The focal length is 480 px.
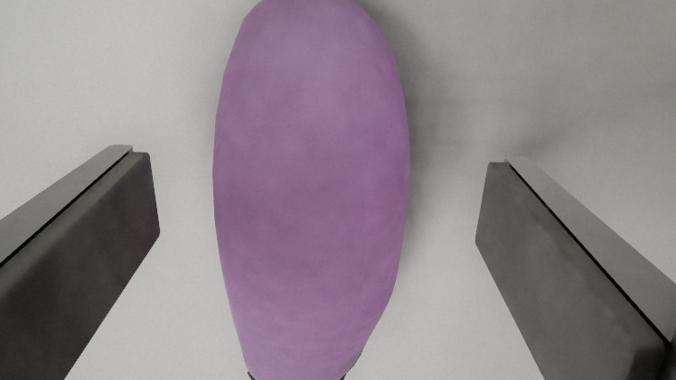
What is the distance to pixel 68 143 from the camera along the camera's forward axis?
0.117m

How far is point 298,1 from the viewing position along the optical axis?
8.2cm

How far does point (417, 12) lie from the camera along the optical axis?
10.5 cm

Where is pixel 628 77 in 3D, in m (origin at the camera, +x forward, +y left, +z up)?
(0.111, -0.067, 0.026)

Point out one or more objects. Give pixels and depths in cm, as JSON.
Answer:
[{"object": "purple toy eggplant", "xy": [316, 131], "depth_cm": 7.4}]

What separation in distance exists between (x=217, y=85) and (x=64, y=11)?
3.5 cm

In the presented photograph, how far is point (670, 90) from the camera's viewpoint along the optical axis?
0.370 ft

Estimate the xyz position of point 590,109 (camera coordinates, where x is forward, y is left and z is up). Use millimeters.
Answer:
(115, -60, 19)

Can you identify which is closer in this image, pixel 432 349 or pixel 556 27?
pixel 556 27

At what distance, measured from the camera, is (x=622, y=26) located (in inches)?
4.21

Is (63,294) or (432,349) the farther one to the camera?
(432,349)

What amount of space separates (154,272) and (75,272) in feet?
0.236

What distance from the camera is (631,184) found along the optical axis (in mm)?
123

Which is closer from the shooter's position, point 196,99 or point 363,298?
point 363,298

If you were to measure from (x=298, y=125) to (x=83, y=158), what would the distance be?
72 mm

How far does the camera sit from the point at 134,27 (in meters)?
0.106

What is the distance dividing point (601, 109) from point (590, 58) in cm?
1.3

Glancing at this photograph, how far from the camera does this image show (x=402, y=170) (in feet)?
0.279
